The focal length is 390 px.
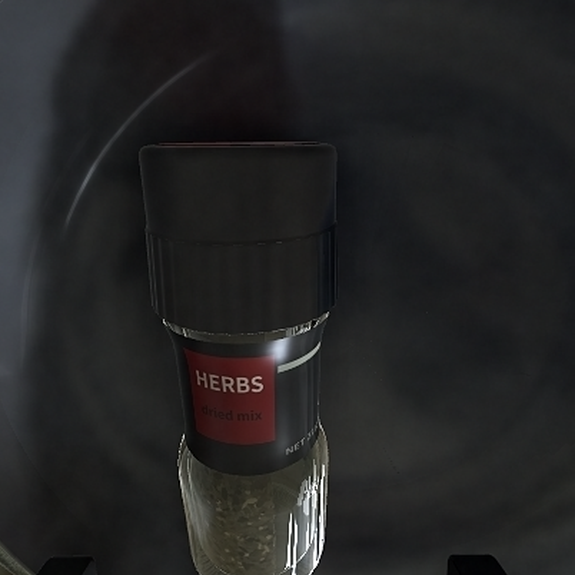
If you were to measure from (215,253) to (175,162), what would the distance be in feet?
0.055

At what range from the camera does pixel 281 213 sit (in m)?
0.070

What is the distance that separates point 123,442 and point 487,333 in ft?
0.409

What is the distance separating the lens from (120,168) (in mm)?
99

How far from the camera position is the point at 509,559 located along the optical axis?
132 millimetres

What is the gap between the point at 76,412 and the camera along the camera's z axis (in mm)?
121

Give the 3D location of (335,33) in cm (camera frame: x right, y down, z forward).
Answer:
(1.1, -5.6, 8.9)

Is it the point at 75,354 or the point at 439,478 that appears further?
the point at 439,478

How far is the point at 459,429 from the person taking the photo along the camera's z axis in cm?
13.5

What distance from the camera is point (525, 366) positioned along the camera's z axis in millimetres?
126

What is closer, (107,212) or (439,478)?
(107,212)

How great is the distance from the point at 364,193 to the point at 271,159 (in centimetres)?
4.8

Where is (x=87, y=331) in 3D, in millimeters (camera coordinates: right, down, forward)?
(-60, 13, 118)

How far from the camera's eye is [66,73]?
0.074m

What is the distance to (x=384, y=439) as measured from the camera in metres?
0.138

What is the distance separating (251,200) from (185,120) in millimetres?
43

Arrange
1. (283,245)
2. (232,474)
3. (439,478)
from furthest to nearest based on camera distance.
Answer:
(439,478), (232,474), (283,245)

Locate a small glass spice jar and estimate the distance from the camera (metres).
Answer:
[248, 412], 0.086 metres
